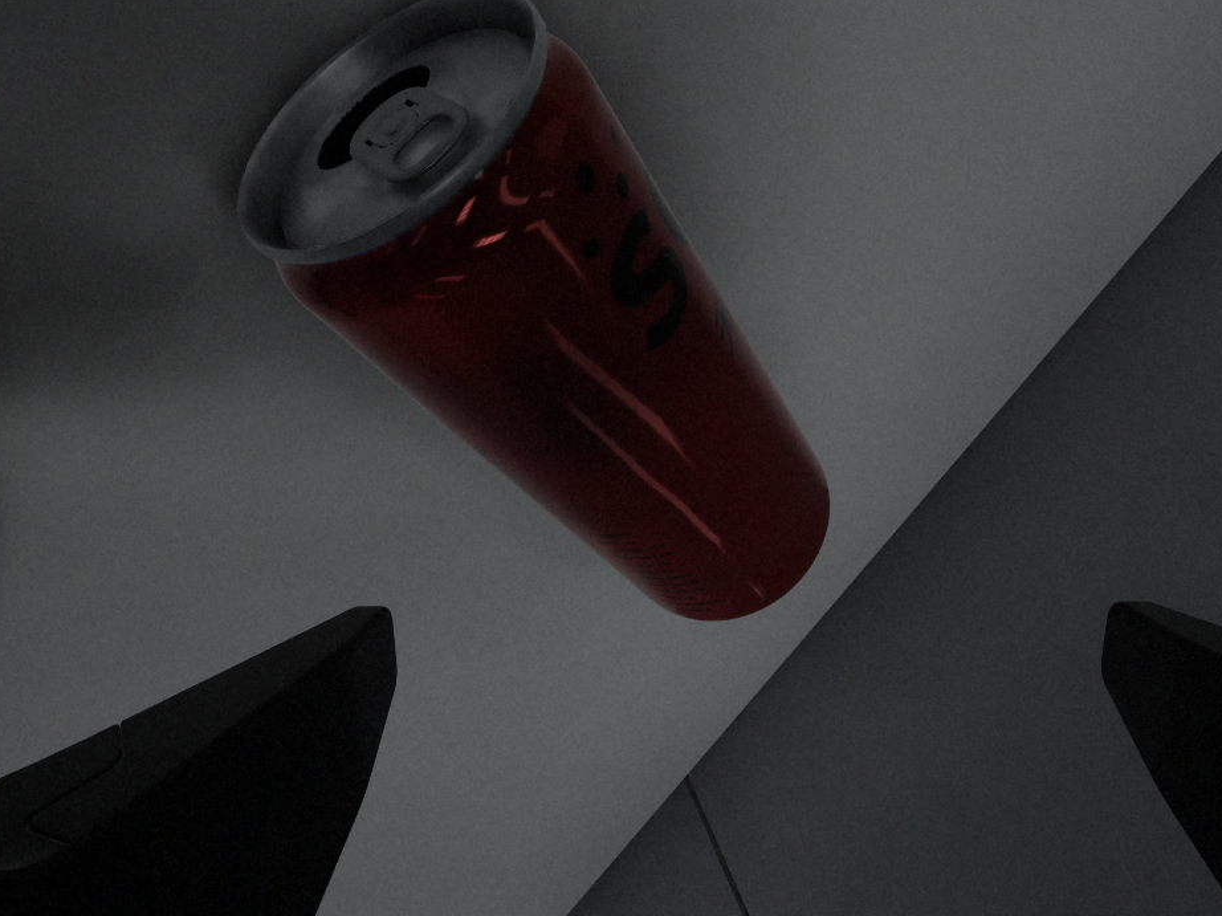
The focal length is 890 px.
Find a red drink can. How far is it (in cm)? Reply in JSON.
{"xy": [473, 190], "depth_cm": 11.5}
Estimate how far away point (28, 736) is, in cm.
23.0
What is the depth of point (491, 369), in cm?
13.4
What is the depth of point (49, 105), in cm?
13.9
